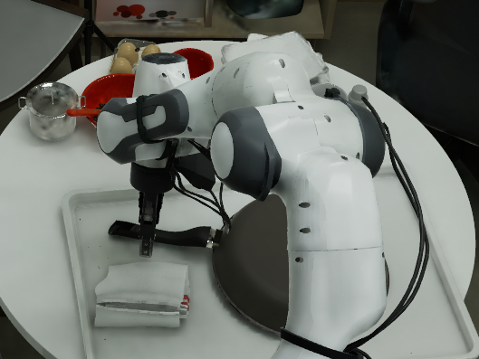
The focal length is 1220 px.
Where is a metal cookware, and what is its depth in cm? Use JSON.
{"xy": [51, 103], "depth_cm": 230.6}
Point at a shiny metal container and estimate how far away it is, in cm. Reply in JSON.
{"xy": [56, 126], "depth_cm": 230.5}
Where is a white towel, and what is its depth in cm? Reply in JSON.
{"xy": [135, 301], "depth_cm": 201.7}
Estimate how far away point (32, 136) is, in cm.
234.3
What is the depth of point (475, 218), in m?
3.184
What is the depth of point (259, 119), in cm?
144.2
